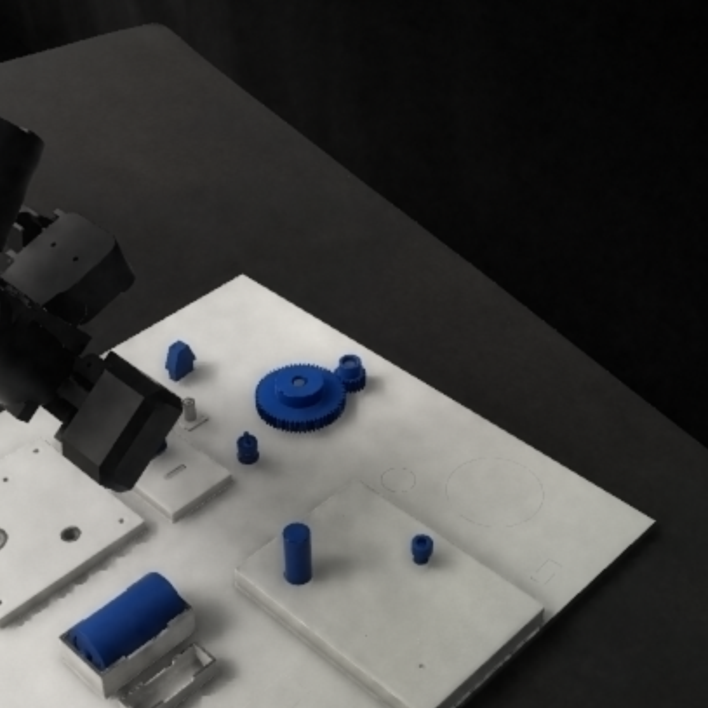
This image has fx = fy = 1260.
[request] the camera and point [60, 103] more than 220 centimeters apart?
[reply] no
[request] For this image, is point [449, 696] less than 33 centimeters away from the camera?
[reply] no
[request] The large blue cylinder at [150, 599]: less than 40 centimeters from camera?
[reply] no
[request] am i right that point [86, 294] is further from camera than point [329, 378]
[reply] no
[request] How far off is point [268, 298] from whoever took this picture?
[reply] Depth: 96.6 centimeters.
[request] What's the camera depth reading for point [340, 623]?
[reply] That's 70.6 centimeters.
[request] If I'm looking through this camera, how far away is point [204, 407]?
[reply] Its depth is about 86.9 centimeters.
[request] how far is it point [329, 378] to the large blue cylinder at [150, 599]
[reply] I'd say 23.8 centimeters.
